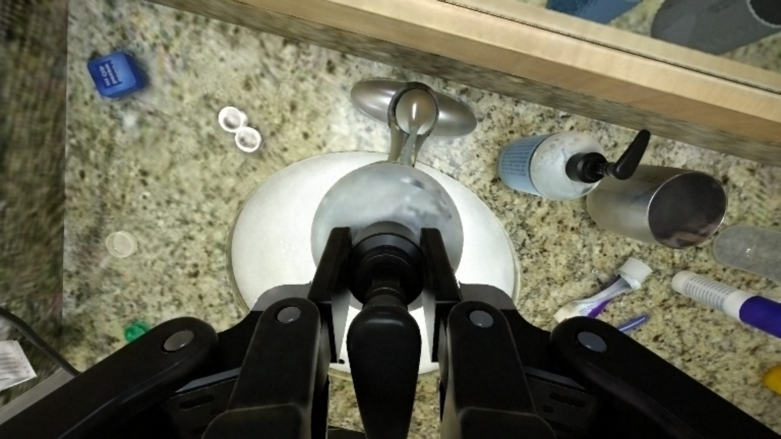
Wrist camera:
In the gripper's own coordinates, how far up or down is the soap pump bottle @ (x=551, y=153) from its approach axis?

Down 1.1 cm

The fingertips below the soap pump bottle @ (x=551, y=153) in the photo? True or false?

True

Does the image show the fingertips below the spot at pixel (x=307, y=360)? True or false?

False

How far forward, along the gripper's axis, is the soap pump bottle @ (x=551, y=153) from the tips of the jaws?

18.2 cm

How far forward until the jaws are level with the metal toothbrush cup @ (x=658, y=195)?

25.7 cm

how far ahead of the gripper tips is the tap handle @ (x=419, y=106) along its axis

22.5 cm

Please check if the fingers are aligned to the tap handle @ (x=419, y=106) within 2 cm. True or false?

False

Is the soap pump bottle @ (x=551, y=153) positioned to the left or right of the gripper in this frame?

Right

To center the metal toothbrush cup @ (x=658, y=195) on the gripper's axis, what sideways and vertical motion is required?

Right 33.5 cm / down 8.3 cm

